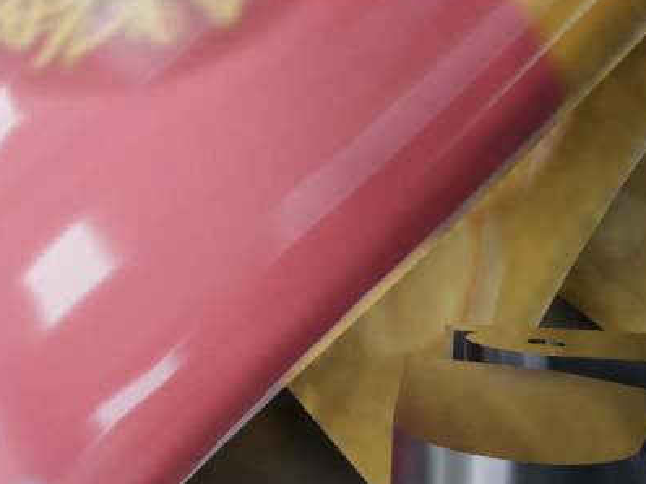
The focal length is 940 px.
In camera coordinates, the spot at x=575, y=363 has a depth of 7.2 centimeters.
From where the picture was taken, the spot at x=633, y=340 is about 8.2 centimeters away.
The camera sees the spot at x=211, y=36 at a depth of 8.7 centimeters.
From the spot at x=302, y=410 to the spot at x=633, y=340 it is 11.3 centimeters.
The camera sees the spot at x=265, y=450 at a depth of 17.4 centimeters.
In this image, the depth of the spot at x=489, y=116 is roughly 7.9 centimeters.
The distance from the camera to the spot at x=283, y=208 is 7.9 centimeters.
